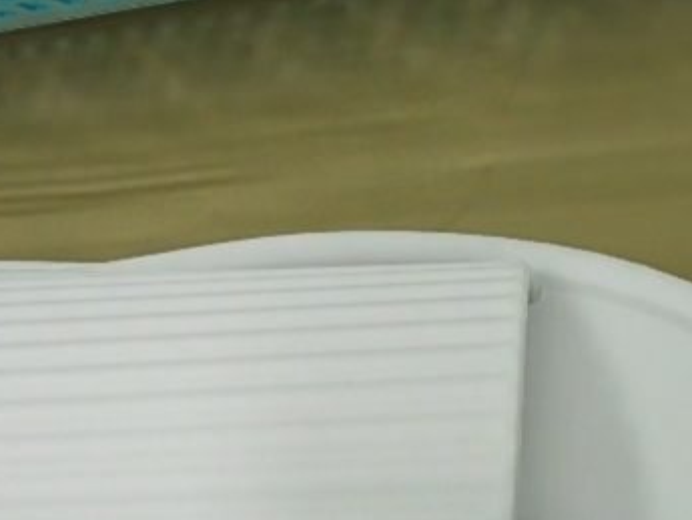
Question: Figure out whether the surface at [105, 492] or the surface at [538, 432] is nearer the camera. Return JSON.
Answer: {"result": "surface at [105, 492]"}

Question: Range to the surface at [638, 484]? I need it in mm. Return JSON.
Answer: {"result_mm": 124}

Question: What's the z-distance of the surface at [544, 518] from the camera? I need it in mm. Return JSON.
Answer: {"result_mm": 126}

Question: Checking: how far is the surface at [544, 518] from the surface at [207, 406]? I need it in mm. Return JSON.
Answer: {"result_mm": 52}

